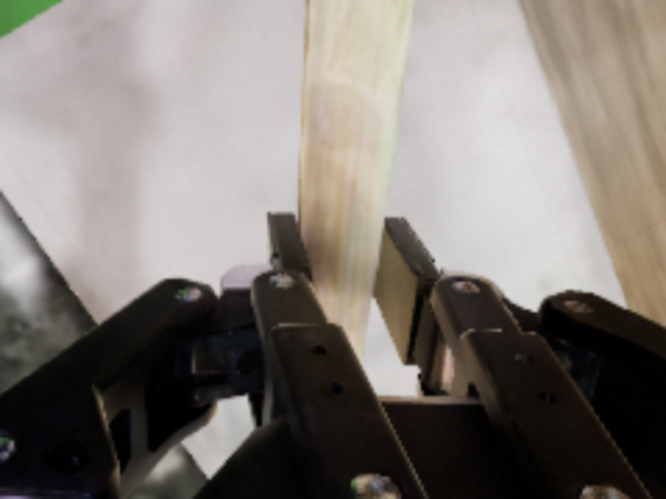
Which lies at a shorter distance from the camera: the spot at (664, 439) or the spot at (397, 313)?
the spot at (664, 439)
What's the distance from my viewpoint to the spot at (645, 210)?
1339 mm
what depth is the spot at (547, 358) at
103 mm
Work out how far the spot at (93, 361) is from the spot at (224, 366).
30 mm
